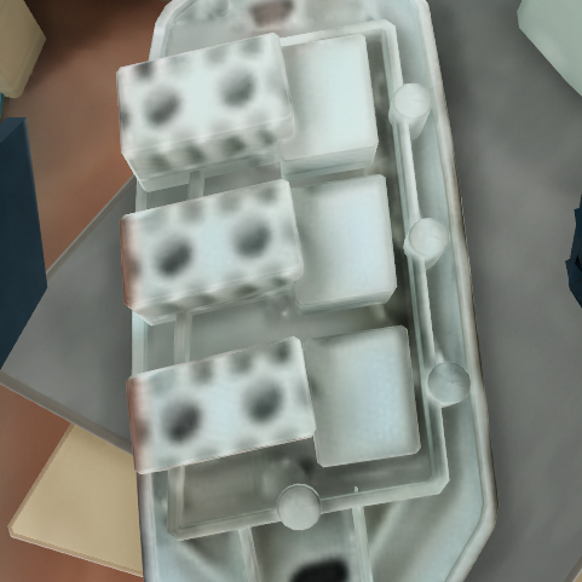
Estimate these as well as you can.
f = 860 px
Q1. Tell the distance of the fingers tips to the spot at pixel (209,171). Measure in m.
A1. 0.03 meters

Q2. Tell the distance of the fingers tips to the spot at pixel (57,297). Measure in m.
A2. 0.06 meters

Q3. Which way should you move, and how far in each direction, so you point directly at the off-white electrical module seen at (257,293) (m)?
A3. Left 0.01 meters / down 0.02 meters

